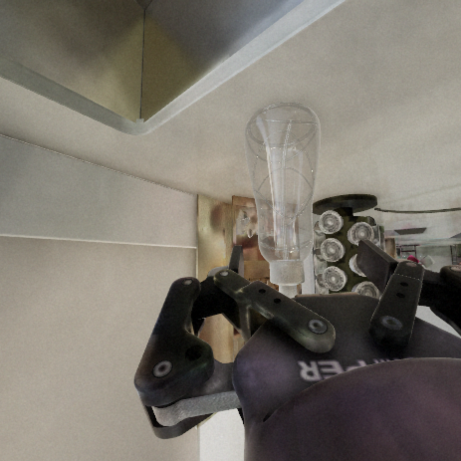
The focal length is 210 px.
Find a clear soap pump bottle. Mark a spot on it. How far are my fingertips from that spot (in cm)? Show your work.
Where the fingertips would meet: pixel (297, 246), depth ≈ 17.1 cm
Clear soap pump bottle: pixel (292, 143), depth ≈ 17.2 cm
Ahead = object depth − fingertip depth = 17.2 − 17.1 = 0.1 cm
Right of the fingertips ≈ -0.3 cm
Down from the fingertips ≈ -8.3 cm
Distance = √(ahead² + right² + down²) = √(0.1² + (-0.3)² + (-8.3)²) = 8.3 cm
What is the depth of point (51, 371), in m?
0.246
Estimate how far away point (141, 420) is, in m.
0.323
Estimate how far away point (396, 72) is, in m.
0.156
